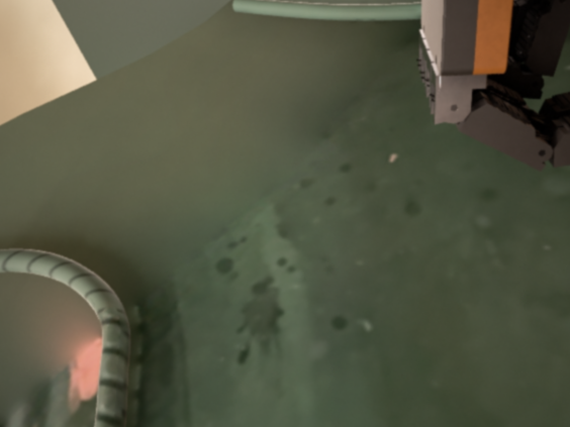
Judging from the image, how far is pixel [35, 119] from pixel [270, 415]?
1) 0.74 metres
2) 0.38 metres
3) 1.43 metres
2
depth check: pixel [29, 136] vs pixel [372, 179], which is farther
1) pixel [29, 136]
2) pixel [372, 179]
1
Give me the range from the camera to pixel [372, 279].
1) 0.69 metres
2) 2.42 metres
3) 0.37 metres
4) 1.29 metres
3
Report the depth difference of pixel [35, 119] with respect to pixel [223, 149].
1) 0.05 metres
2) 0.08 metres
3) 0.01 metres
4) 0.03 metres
2
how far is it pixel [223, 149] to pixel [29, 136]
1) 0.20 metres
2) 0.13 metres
1
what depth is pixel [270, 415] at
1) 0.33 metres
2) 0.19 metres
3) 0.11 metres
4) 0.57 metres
1
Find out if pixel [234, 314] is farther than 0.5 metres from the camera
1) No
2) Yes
1
